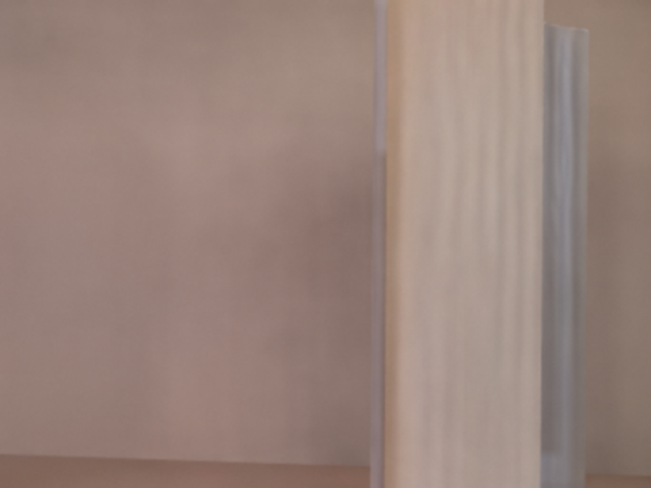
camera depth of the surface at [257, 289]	54.9 centimeters
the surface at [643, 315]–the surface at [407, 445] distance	25.3 centimeters
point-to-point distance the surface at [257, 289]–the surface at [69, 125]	14.4 centimeters
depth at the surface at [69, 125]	55.8 centimeters
